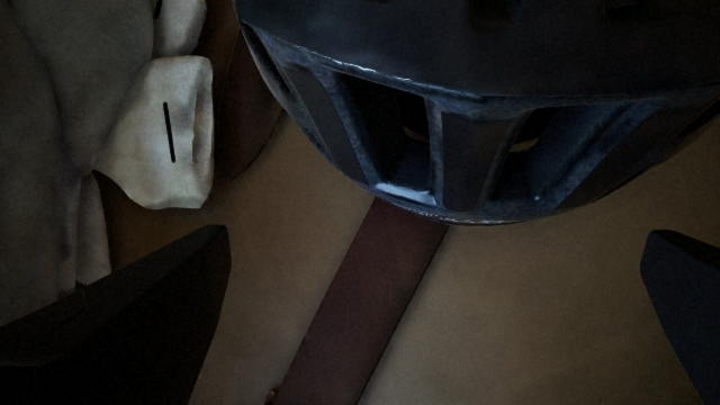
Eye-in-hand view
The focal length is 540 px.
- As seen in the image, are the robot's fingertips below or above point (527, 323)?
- above
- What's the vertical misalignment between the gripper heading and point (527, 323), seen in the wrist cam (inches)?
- 4.3 in down
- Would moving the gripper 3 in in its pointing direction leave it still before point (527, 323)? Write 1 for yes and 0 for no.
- 1
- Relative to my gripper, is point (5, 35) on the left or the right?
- left
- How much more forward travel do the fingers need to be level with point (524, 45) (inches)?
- 1.3 in
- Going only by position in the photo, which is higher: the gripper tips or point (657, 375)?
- the gripper tips
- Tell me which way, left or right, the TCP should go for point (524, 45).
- right
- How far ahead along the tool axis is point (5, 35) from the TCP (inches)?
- 7.8 in
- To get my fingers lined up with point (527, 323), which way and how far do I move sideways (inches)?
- 2.5 in to the right
